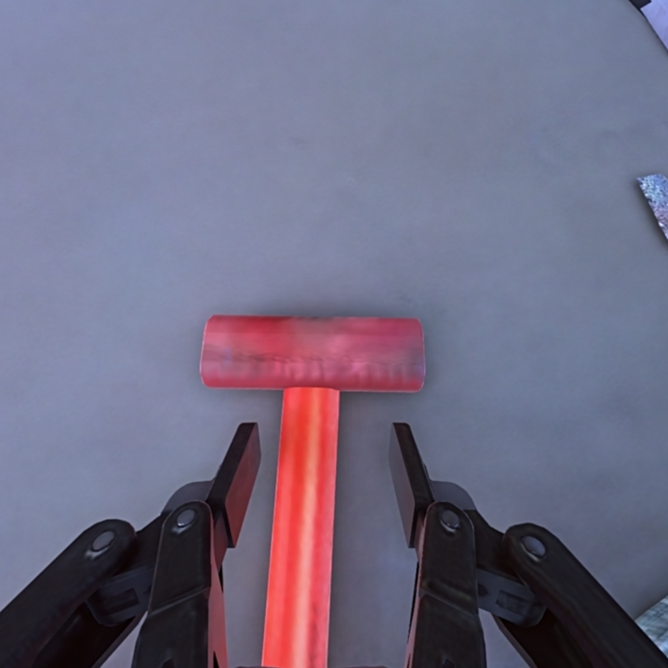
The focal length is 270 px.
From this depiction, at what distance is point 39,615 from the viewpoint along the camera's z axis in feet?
0.178

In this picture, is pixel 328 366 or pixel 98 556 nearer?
pixel 98 556

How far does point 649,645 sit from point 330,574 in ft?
0.328

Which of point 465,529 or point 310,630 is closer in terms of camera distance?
point 465,529

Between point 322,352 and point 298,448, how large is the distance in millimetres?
43

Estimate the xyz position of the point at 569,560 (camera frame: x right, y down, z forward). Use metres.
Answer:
(0.054, 0.052, 0.063)

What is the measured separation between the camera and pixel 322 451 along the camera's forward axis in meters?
0.120

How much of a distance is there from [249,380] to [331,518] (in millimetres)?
70

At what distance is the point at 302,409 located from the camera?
0.123 meters

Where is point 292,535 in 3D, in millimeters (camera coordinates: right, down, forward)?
(-17, 84, 114)

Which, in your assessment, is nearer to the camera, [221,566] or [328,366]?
[221,566]

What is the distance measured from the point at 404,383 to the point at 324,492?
0.058 meters

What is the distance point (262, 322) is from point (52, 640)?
0.103m

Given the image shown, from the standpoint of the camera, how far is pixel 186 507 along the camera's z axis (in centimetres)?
7.5

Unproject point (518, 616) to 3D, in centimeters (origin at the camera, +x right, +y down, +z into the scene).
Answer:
(4.5, 6.9, 6.8)

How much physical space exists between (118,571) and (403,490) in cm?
8.2

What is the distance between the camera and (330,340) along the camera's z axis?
12.2cm

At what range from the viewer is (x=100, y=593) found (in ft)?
0.211

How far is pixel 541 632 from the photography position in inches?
2.71

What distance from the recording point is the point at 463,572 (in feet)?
0.199

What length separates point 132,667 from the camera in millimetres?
45
